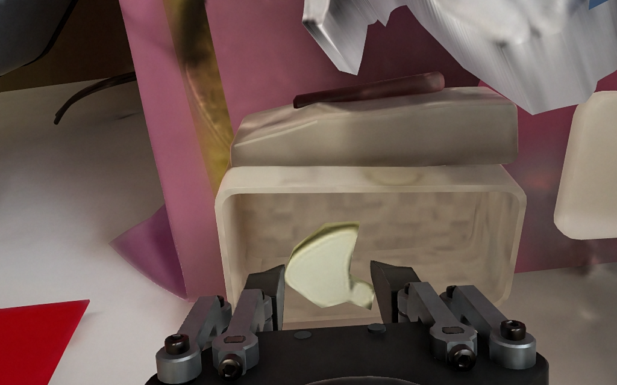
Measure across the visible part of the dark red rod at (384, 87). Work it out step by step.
Actual size ≈ 7.3 cm
Edges: (294, 99), (444, 80)
Size in pixels = √((444 - 294)² + (99 - 80)²) = 151 px
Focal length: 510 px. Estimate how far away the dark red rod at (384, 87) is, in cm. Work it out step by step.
Distance = focal length × actual size / size in pixels = 510 × 7.3 / 151 = 24.7 cm
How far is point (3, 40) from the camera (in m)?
0.767
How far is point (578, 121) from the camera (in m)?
0.254
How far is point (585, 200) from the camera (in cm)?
26.8
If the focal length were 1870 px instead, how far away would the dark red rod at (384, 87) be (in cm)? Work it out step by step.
Distance = focal length × actual size / size in pixels = 1870 × 7.3 / 151 = 90.4 cm
